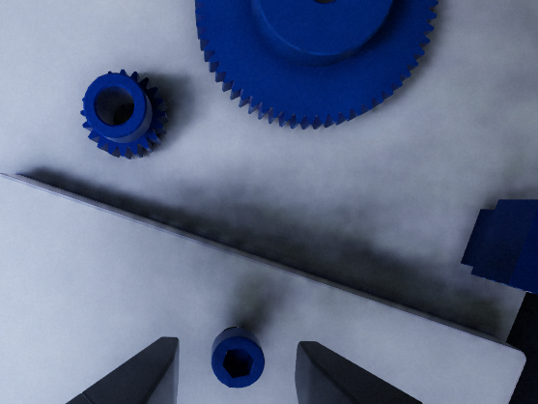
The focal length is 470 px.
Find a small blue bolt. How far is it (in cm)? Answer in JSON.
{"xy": [241, 362], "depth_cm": 11.4}
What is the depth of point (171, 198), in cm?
13.4
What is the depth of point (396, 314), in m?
0.123
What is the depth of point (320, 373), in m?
0.085
